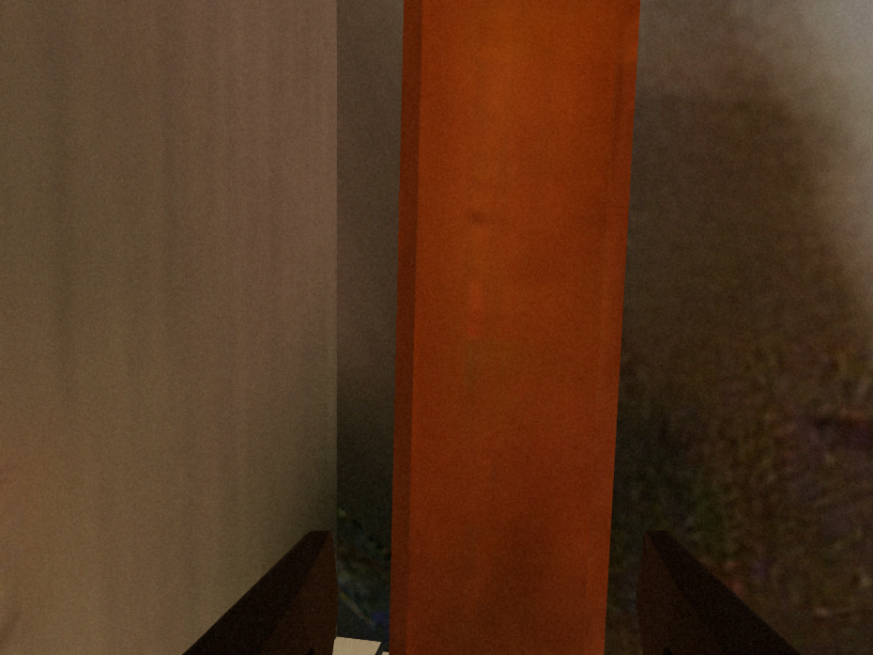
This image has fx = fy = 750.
<question>Tell me which way, left or right, the TCP should go for pixel (125, 262).</question>
<answer>Left.</answer>
<question>In a straight line, how far is pixel (48, 428) from the fingertips in inches?</question>
<answer>6.1 in.</answer>
<question>How much more forward travel do the fingers need to be level with pixel (125, 262) in inches?</question>
<answer>5.4 in.</answer>
<question>To get my fingers lined up with pixel (114, 546), which way and how far do I move sideways in inches?</question>
<answer>4.6 in to the left.</answer>
<question>How much does the wrist need to advance for the fingertips to be even with pixel (114, 546) in inches?</question>
<answer>3.9 in.</answer>
